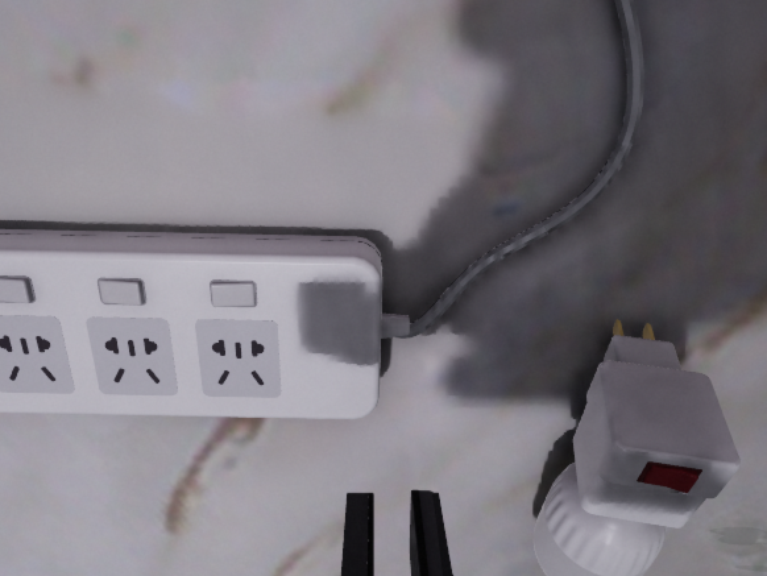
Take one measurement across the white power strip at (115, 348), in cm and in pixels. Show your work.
Real size ≈ 7.5 cm
Edge pixels: (114, 414), (118, 232)
Size in pixels = sqrt((118 - 114)^2 + (414 - 232)^2) = 182 px
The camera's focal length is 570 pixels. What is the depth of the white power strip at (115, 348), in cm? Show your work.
Distance = focal length * real size / size in pixels = 570 * 7.5 / 182 = 23.5 cm
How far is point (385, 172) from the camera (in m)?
0.226
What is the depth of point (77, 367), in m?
0.227
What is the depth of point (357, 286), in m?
0.213
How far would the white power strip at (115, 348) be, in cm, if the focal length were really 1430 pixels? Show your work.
Distance = focal length * real size / size in pixels = 1430 * 7.5 / 182 = 58.9 cm
